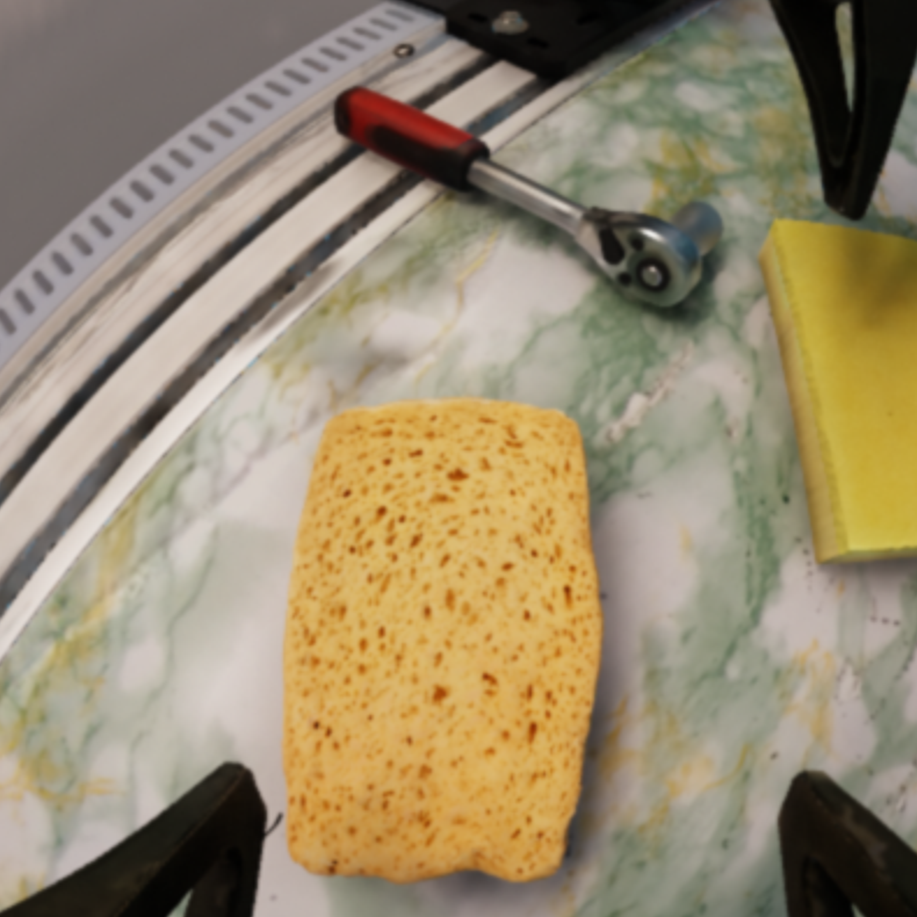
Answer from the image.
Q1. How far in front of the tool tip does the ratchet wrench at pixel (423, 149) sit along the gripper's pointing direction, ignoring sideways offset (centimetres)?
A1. 17 centimetres

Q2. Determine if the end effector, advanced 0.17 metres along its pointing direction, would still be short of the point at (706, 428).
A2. No

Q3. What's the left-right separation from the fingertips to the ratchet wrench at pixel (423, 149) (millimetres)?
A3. Left by 37 millimetres

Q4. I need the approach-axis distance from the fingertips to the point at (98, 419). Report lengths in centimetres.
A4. 11 centimetres

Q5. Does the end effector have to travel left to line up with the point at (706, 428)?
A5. No

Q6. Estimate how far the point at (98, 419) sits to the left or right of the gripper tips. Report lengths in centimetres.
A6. Left by 14 centimetres

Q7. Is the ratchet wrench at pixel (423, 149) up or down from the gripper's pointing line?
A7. Up

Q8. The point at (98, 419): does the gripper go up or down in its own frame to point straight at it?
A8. Up

